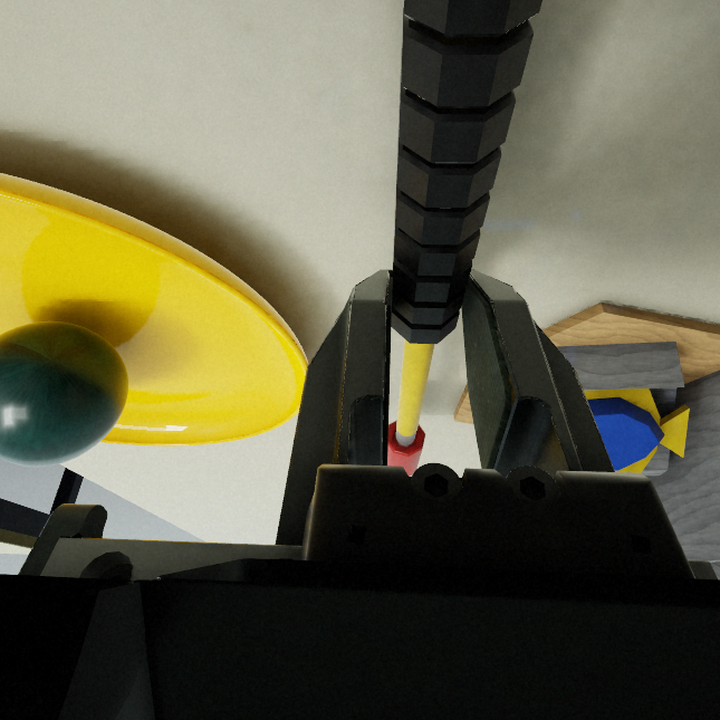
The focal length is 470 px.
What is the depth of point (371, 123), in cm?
11.7
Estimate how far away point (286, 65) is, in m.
0.105
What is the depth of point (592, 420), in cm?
8.1
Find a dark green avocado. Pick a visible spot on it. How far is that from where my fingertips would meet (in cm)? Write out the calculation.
Where the fingertips would meet: at (426, 276), depth ≈ 12.6 cm
Dark green avocado: at (53, 402), depth ≈ 15.7 cm
Forward = object depth - fingertip depth = 15.7 - 12.6 = 3.1 cm
Right of the fingertips ≈ -12.0 cm
Down from the fingertips ≈ 3.8 cm
Straight-line distance = √(forward² + right² + down²) = √(3.1² + (-12.0)² + 3.8²) = 13.0 cm
